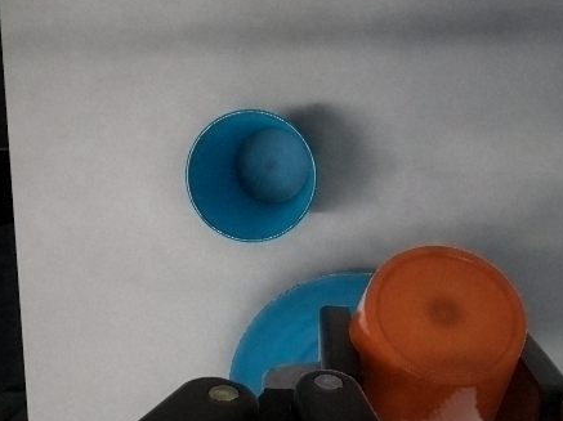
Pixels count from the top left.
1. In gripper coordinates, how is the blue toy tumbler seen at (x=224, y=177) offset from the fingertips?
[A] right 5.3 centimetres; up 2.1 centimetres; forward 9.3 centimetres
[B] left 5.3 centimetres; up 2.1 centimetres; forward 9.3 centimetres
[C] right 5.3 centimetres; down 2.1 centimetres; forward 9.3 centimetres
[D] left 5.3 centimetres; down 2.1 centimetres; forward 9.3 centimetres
[B]
